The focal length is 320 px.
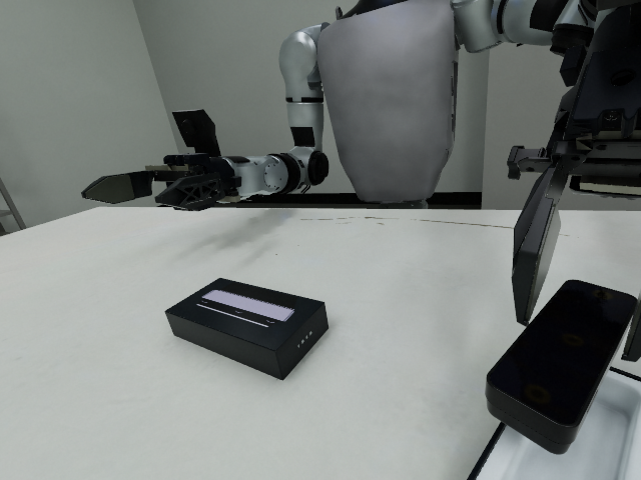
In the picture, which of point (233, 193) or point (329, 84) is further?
point (329, 84)

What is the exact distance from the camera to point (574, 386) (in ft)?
0.325

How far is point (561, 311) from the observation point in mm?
131

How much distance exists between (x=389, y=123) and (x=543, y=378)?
43.6cm

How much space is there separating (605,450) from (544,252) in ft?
0.285

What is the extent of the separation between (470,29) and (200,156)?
1.241 ft

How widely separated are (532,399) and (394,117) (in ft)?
1.449

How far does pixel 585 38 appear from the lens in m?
0.256

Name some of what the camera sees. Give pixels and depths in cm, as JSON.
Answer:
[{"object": "black box lid", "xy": [232, 332], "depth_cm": 20.8}]

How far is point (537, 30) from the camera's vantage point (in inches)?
12.77

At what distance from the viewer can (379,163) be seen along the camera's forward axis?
1.687 feet

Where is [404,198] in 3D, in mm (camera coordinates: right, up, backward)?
(141, 70, -530)

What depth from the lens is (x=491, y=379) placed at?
0.106 meters

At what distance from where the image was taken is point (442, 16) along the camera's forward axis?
1.346 ft

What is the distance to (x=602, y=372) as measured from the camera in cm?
10.2

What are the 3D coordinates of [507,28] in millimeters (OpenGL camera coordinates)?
(214, 244, -355)

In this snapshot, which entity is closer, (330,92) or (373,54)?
(373,54)
